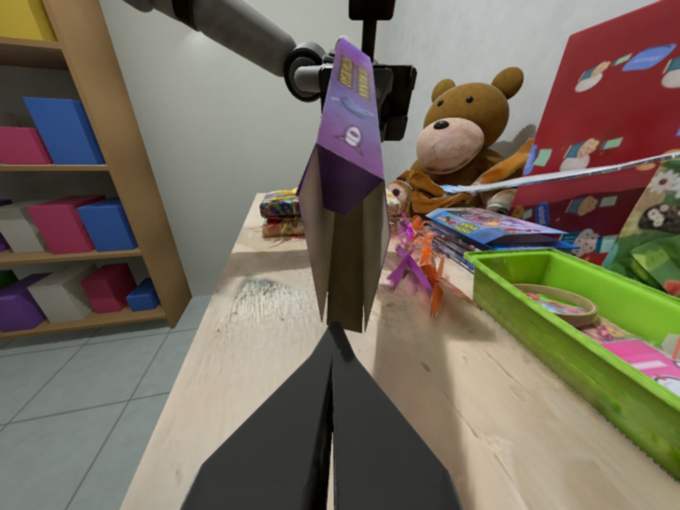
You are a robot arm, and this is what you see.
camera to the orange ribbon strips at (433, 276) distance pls 0.352 metres
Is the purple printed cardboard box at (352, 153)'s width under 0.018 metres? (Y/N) N
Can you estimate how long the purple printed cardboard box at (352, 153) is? 0.144 metres
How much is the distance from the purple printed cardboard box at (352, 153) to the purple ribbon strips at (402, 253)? 0.341 metres
